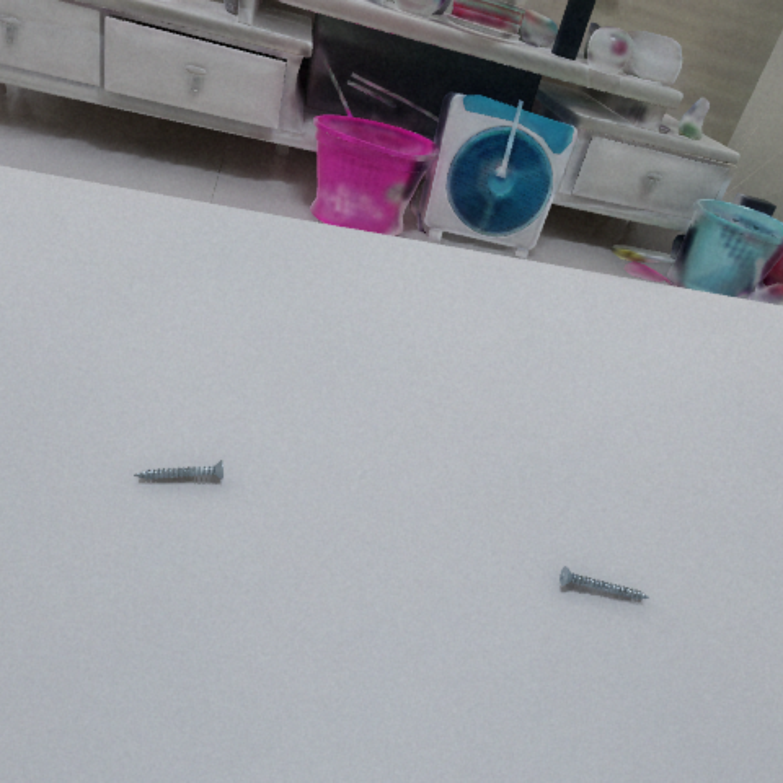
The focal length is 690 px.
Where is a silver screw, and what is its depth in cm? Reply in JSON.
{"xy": [566, 573], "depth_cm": 23.7}
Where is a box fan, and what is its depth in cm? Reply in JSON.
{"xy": [470, 186], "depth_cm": 177.3}
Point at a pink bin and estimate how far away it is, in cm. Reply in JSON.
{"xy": [393, 163], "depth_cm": 157.6}
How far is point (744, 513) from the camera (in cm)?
30.8
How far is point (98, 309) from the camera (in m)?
0.310
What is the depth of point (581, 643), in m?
0.221
